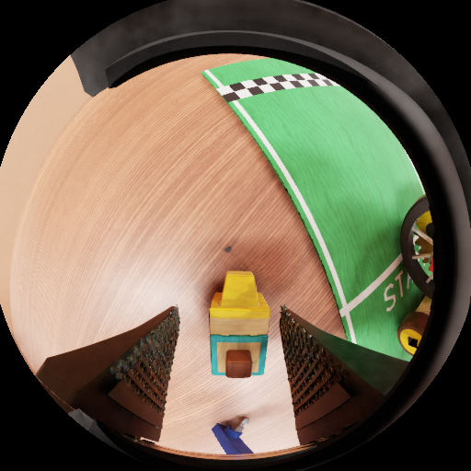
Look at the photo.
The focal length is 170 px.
Q1. Does the TCP fall short of the point at <120, 293> after 3.9 cm along its heading? (Y/N)
A1. N.

Q2. how much sideways and how much vertical for the gripper to target the point at <163, 275>
A rough figure will do. Tell me briefly.
A2. Approximately 5 cm to the left and 1 cm up.

Q3. Should the gripper go up or down in the onboard camera view so it's aimed squarely at the point at <283, 141>? Answer in a sentence.
A3. It has to go up to point at the point at <283, 141>.

Q4. If you want to line up with the point at <283, 141>, is it a left or a right move? Tell me briefly.
A4. Right, that's it.

Q5. My fingers vs the point at <120, 293>: how far apart, left to right? A rough figure will do. Tell me briefly.
A5. 9 cm to the left, roughly.

Q6. What's the distance from my viewpoint to the point at <163, 275>? A rough figure will do. Tell me briefly.
A6. Approximately 11 cm.

